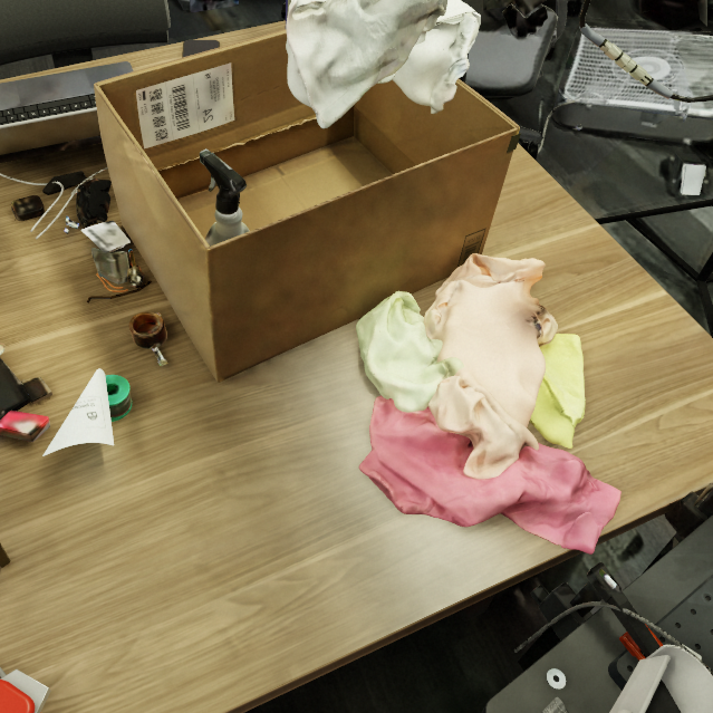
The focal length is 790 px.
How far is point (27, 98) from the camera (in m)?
1.474
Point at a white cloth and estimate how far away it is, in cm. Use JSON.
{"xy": [338, 8], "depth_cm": 88.2}
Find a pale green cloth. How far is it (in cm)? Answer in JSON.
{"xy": [393, 349], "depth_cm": 106.4}
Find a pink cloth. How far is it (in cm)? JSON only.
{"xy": [536, 497], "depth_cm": 92.8}
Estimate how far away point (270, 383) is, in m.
1.085
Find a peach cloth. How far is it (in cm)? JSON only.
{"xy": [477, 321], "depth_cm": 106.8}
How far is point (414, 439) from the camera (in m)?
1.000
